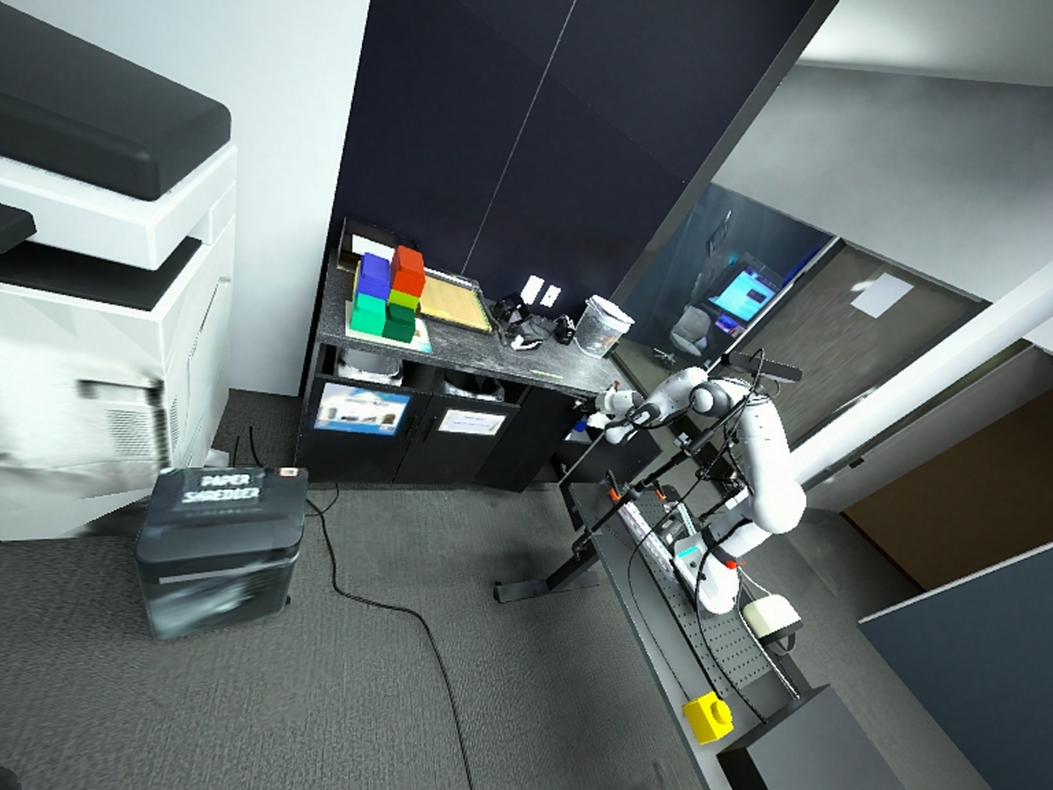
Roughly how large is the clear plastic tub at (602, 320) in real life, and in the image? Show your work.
Actual size ≈ 30.7 cm
Edges: (579, 348), (615, 305)
Size in the image = √((615 - 579)² + (348 - 305)²) = 56 px
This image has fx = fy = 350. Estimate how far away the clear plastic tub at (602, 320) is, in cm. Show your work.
Depth = focal length × actual size / size in the image = 350 × 30.7 / 56 = 191.9 cm
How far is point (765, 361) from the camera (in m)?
0.77
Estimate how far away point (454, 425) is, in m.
1.51
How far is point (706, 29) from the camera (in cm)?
133.7
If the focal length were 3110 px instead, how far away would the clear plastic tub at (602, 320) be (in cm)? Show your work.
Depth = focal length × actual size / size in the image = 3110 × 30.7 / 56 = 1704.9 cm
